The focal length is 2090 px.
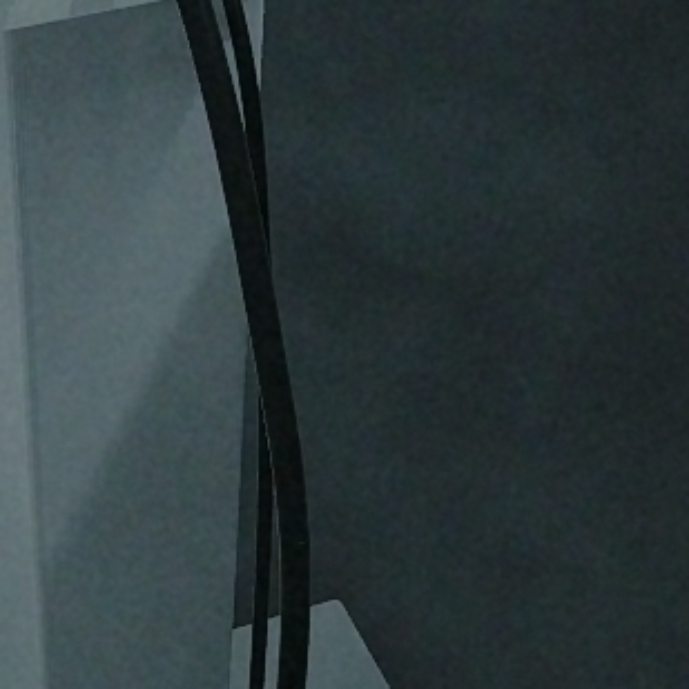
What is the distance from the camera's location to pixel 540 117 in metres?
1.752

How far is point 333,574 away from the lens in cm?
136.7

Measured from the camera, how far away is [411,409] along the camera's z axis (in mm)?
1486

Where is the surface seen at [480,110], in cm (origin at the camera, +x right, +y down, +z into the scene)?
(11.3, -19.3, 175.2)

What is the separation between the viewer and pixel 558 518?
55.83 inches

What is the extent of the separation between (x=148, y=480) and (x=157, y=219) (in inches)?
5.75

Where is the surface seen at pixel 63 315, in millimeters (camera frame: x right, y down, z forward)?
(-112, -11, 841)

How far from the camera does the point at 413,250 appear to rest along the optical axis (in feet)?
5.294

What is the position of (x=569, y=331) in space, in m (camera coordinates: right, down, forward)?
(0.168, -0.010, 1.560)

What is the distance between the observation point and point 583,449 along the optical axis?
146.9cm

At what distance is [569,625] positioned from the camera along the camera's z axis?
4.424ft

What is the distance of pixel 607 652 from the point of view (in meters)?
1.334

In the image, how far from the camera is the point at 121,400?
887mm
